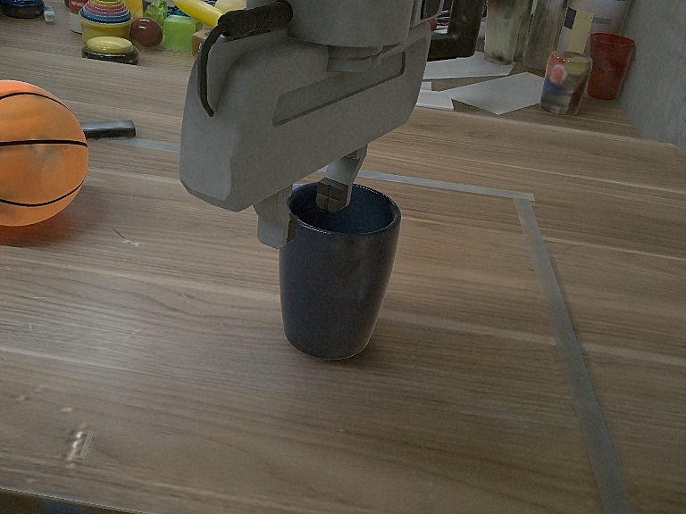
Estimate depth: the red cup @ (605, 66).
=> 1.297 metres.
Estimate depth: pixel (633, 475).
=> 0.457 metres.
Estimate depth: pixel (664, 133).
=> 1.091 metres.
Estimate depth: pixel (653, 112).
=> 1.152 metres.
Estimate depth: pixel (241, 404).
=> 0.473 metres.
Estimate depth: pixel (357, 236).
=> 0.458 metres.
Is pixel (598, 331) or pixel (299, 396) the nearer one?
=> Pixel (299, 396).
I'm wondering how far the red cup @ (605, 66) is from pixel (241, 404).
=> 1.068 metres.
